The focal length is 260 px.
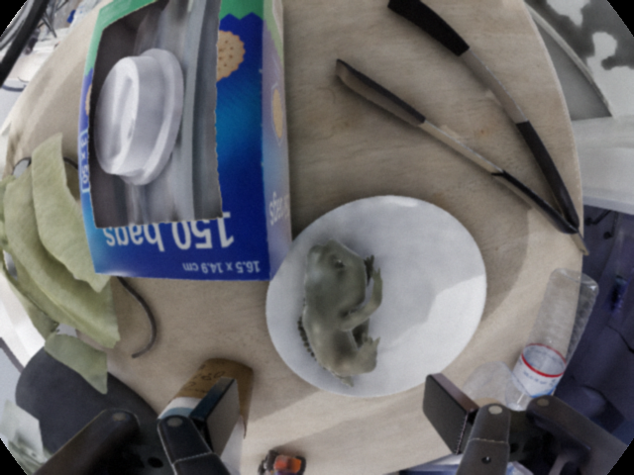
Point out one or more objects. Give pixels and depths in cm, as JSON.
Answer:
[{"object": "green cloth", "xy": [51, 302], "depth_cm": 16.2}, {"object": "clear plastic bottle", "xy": [577, 293], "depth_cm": 14.7}, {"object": "black cord", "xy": [154, 334], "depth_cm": 21.9}, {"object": "white cup lid", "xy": [125, 134], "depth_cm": 10.5}]

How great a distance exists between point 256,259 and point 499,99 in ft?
0.731

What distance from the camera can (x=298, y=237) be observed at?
0.566 ft

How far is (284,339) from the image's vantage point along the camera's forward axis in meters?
0.197

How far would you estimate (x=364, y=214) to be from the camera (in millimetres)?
172

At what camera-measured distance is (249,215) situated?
11.0cm

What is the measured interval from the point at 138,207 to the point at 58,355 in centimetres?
22.2

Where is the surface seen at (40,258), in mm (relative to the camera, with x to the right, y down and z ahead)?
(-272, 21, 148)

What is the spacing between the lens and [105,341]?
0.191 metres

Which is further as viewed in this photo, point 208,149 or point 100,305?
point 100,305

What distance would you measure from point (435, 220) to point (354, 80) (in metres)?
0.111

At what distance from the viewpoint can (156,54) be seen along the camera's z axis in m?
0.098

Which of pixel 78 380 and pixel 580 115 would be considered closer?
pixel 78 380

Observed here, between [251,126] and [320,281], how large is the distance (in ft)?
0.332

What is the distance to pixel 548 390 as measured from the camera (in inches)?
6.47

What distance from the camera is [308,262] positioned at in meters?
0.166

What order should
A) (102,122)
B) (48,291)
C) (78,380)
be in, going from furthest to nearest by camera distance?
(78,380), (48,291), (102,122)

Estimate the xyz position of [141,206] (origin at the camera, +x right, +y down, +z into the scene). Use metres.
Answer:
(-0.112, -0.020, 0.137)
